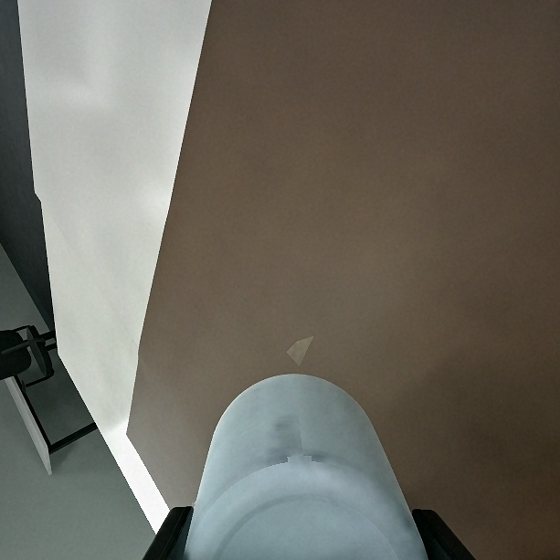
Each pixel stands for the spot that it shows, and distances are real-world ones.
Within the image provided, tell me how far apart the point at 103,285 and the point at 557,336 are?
0.839 meters

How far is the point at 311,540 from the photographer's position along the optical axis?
0.261 feet

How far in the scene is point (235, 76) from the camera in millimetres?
380

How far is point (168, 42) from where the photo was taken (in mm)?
439

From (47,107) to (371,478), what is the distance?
0.949 m

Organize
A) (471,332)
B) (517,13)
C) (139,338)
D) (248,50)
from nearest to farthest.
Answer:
(517,13) → (471,332) → (248,50) → (139,338)

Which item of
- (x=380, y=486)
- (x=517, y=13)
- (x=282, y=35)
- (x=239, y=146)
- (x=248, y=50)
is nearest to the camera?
(x=380, y=486)

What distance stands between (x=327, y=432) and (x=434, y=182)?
234 mm

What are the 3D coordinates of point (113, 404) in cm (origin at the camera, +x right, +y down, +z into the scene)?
(-52.1, 38.9, 112.2)

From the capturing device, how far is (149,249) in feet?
2.058

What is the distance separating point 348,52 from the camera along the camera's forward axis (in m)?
0.291

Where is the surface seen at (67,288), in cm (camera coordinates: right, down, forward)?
(-66.1, 2.5, 111.2)

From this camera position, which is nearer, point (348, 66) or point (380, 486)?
point (380, 486)

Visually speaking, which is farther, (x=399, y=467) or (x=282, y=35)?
(x=399, y=467)

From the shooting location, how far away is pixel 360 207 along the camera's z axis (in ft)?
1.063

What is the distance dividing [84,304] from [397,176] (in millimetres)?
994

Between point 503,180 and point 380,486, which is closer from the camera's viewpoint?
point 380,486

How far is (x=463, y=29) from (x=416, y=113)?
0.179 ft

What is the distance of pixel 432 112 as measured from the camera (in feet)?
0.860

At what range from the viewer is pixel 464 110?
0.815 feet

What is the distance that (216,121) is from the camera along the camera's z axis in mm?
418

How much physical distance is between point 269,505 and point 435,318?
0.263m

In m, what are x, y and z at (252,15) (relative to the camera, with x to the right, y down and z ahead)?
(-0.026, -0.252, 0.344)
